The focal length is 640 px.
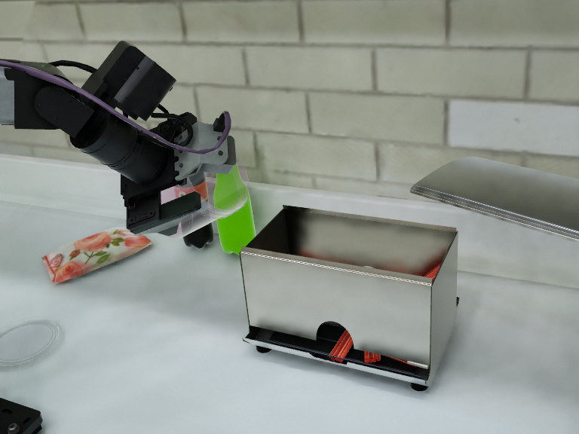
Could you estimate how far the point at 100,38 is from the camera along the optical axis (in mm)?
1104

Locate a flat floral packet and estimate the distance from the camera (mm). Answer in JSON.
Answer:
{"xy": [105, 241], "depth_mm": 1122}

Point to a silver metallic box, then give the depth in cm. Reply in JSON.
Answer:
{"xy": [534, 209], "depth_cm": 65.6}

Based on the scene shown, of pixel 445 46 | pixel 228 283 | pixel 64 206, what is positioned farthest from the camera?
pixel 64 206

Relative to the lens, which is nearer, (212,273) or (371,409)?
(371,409)

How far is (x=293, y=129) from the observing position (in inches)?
40.24

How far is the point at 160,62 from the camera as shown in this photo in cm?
107.4

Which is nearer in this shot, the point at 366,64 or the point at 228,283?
the point at 366,64

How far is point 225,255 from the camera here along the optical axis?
3.560 ft

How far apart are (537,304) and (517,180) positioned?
25.9 cm

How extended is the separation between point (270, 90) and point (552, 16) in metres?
0.420

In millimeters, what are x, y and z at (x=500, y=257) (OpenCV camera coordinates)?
(312, 60, 950)

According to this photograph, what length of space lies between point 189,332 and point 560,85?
59.7 cm

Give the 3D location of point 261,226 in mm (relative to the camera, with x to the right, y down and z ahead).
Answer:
(-49, 16, 1118)

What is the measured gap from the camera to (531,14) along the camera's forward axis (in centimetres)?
79.8

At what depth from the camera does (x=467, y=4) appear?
0.825m

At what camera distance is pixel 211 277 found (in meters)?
1.028

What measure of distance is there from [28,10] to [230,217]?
0.535 metres

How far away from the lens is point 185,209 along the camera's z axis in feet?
2.498
